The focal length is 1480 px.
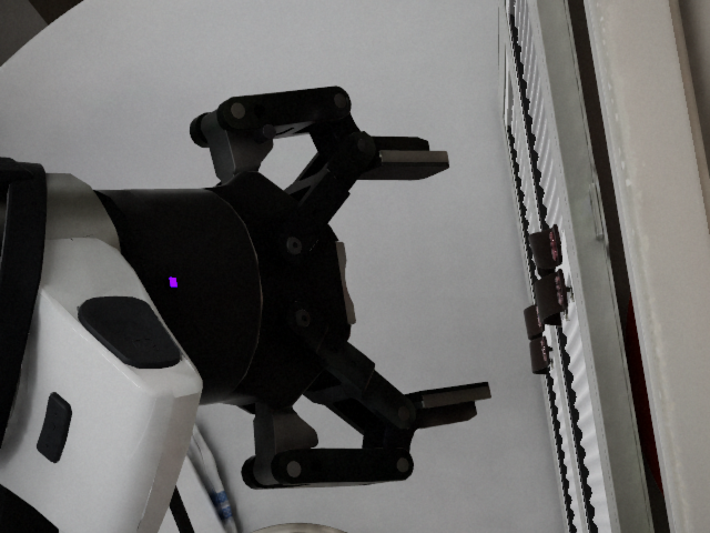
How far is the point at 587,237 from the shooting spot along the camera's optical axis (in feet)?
2.123

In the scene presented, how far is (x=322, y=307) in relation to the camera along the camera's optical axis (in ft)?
1.724

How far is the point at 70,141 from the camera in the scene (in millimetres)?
1288

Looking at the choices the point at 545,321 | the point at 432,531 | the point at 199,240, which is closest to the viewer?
the point at 199,240

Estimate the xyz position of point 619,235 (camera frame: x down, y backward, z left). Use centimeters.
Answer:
(-1.4, -68.8, -12.3)

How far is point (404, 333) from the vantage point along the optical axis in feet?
4.037

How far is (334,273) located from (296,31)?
78.2 cm

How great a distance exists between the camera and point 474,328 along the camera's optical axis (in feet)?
4.021

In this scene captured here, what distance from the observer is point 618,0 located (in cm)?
41.4

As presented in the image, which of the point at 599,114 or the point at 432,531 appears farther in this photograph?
the point at 432,531

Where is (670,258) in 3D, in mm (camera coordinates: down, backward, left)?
(-2, -401, -86)

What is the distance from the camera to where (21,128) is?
1295mm

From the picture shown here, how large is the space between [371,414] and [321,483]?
0.042 meters

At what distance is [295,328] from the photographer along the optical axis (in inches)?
20.05

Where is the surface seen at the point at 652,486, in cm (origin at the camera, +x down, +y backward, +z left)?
(9.9, -66.7, -13.4)

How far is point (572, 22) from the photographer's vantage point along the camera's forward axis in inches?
27.84

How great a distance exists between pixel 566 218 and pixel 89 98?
0.709 m

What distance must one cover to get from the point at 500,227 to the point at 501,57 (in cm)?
19.4

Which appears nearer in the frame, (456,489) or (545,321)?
(545,321)

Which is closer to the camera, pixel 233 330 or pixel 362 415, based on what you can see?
pixel 233 330

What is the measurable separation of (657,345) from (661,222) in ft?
0.111

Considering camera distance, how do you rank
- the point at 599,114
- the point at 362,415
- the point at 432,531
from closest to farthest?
the point at 362,415, the point at 599,114, the point at 432,531

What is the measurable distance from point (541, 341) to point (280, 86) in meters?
0.379
